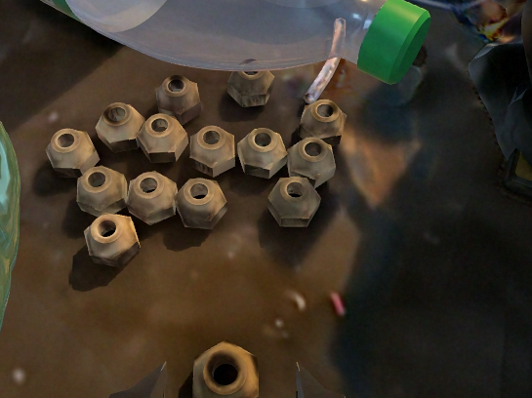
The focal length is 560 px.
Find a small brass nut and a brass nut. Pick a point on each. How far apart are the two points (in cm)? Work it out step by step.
Small brass nut: pixel (280, 202), depth: about 23.7 cm
Brass nut: pixel (207, 394), depth: about 20.0 cm
Gap in the image plane: about 7.5 cm
Depth gap = 23.7 - 20.0 = 3.7 cm
Straight-line distance = sqrt(gap in the image plane^2 + depth gap^2) = sqrt(7.5^2 + 3.7^2) = 8.4 cm
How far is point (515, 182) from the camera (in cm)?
25.6
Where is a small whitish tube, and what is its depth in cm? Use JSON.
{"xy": [312, 97], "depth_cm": 27.3}
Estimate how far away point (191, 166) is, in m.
0.259
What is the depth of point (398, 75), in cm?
21.9
